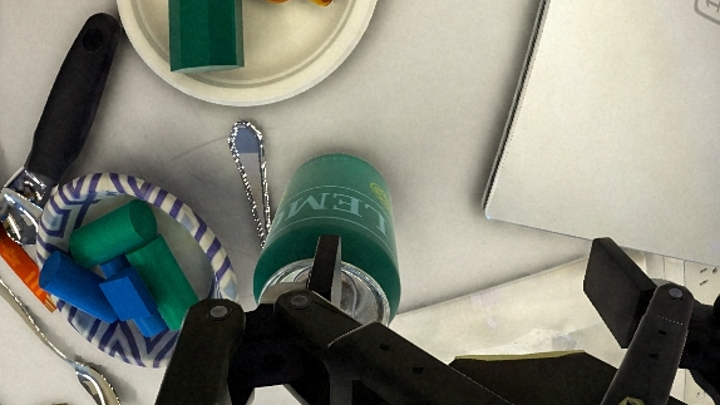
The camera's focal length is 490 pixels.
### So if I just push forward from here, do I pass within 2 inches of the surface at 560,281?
no

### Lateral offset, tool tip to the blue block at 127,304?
7.3 inches to the left

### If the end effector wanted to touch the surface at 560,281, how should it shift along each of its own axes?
3.7 inches to the right, 3.4 inches down and 4.5 inches forward

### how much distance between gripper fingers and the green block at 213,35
6.1 inches

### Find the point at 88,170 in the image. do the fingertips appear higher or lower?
lower

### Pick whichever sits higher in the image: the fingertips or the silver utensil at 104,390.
the fingertips

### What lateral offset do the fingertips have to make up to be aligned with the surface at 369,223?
1.3 inches to the left

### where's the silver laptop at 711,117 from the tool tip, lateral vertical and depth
7.4 inches to the right, 1.3 inches up and 4.2 inches forward

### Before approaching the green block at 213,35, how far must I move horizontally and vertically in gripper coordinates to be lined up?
4.4 inches to the left and 2.8 inches up

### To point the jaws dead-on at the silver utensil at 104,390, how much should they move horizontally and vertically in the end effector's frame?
10.6 inches to the left and 8.7 inches down

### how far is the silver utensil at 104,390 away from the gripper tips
14.6 inches

